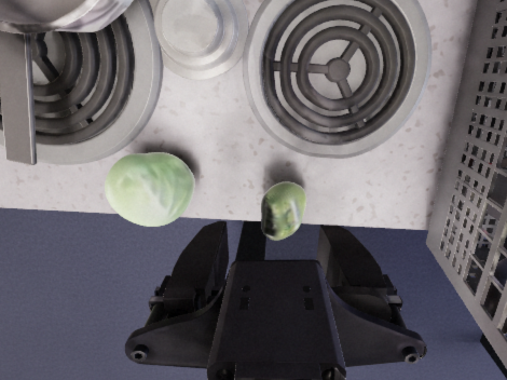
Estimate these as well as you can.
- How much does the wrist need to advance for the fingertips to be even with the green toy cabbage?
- 23 millimetres
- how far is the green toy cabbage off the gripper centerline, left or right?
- left by 76 millimetres
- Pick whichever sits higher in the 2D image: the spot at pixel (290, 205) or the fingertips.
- the spot at pixel (290, 205)
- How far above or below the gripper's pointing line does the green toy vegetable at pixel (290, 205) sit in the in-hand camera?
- up by 5 millimetres
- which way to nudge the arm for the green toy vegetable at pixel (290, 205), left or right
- right
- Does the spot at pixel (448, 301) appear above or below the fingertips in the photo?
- below
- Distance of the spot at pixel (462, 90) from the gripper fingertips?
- 159 millimetres
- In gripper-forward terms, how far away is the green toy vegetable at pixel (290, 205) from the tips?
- 37 millimetres
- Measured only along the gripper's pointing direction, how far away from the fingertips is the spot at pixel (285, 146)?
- 67 millimetres
